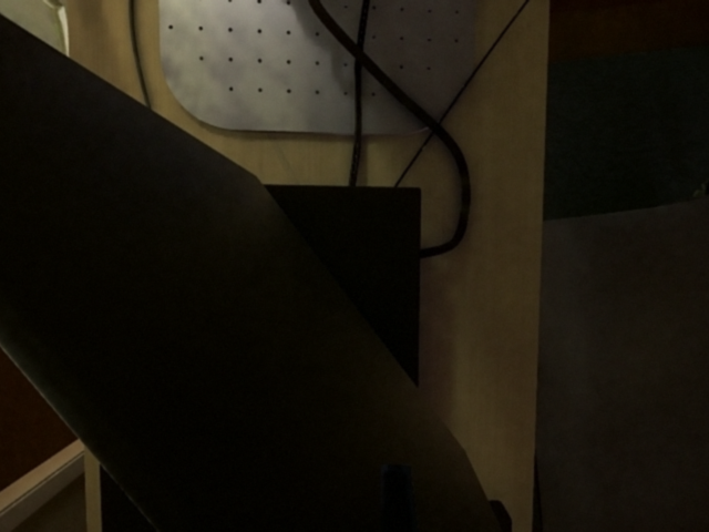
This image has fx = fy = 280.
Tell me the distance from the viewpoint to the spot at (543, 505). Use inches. About 44.4 inches.
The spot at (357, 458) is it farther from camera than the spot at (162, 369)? Yes.
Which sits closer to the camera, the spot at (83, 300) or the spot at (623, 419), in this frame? The spot at (83, 300).
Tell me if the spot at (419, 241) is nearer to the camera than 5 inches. No.
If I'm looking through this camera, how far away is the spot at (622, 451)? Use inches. About 33.1 inches.
